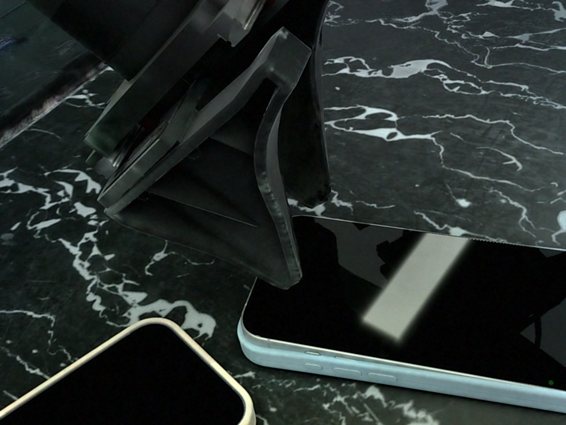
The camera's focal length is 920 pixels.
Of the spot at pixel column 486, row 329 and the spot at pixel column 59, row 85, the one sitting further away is the spot at pixel column 59, row 85.
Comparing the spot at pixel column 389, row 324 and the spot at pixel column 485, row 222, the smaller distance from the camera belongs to the spot at pixel column 389, row 324.
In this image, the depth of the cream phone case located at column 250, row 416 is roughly 35.1 cm.
